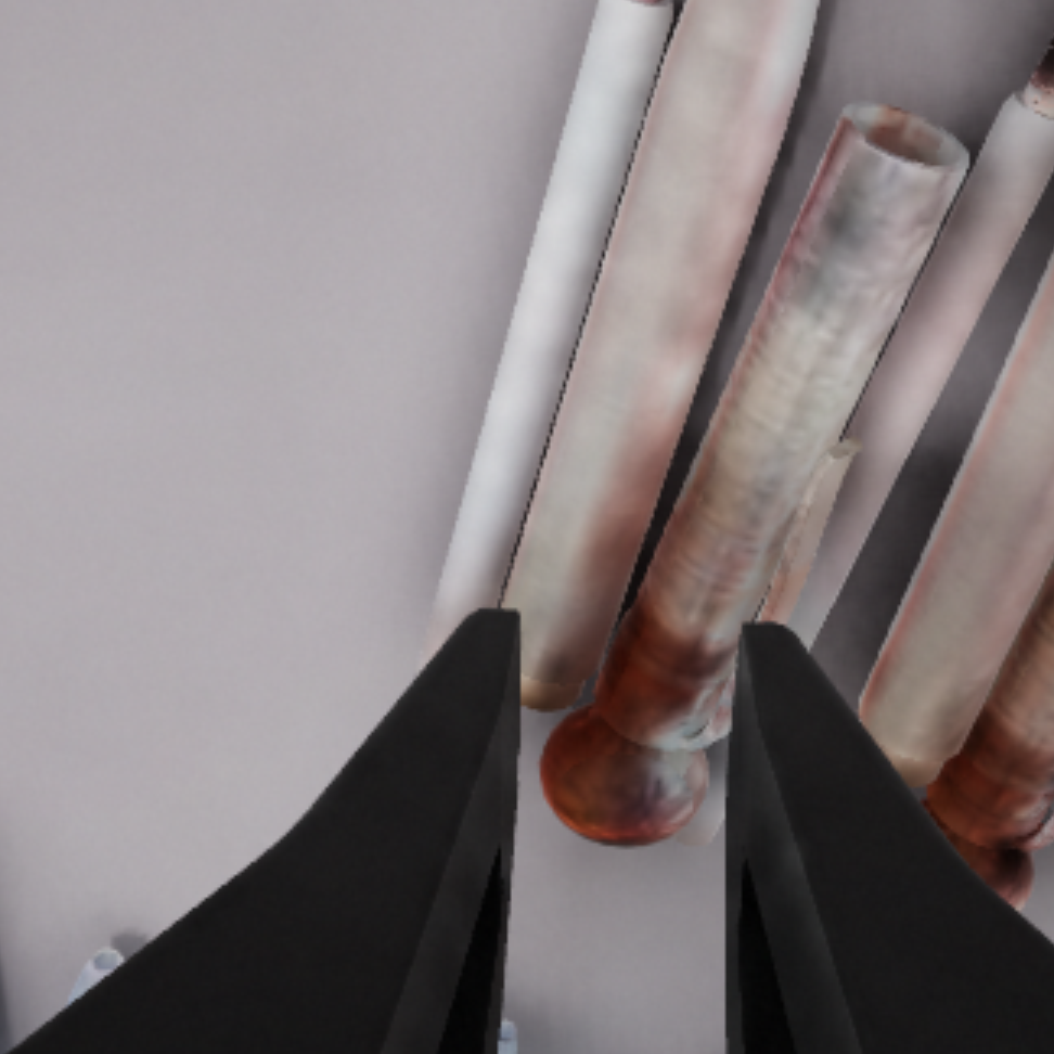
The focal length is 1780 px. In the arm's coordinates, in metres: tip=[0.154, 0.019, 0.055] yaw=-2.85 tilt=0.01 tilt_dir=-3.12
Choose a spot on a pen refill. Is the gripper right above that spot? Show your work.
Pen refill: at (479, 531)
Spot straight below the gripper: (631, 363)
Offset right in the image ≈ -0.014 m
Offset up in the image ≈ -0.022 m
Image right, in the arm's axes = (cos(yaw), sin(yaw)) = (cos(-2.85), sin(-2.85)) = (-0.958, -0.287)
Image up, in the arm's axes = (-sin(yaw), cos(yaw)) = (0.287, -0.958)
Move = offset right × image right + offset up × image up = -0.014 × (-0.958, -0.287) + (-0.022) × (0.287, -0.958) = (0.007, 0.025) m
Target = tip + move = (0.154, 0.019) + (0.007, 0.025) = (0.161, 0.044) m
Distance to move = √(0.007² + 0.025²) = 0.026 m
Lined up (within 0.02 m)? 0.026 ≥ 0.02, so no
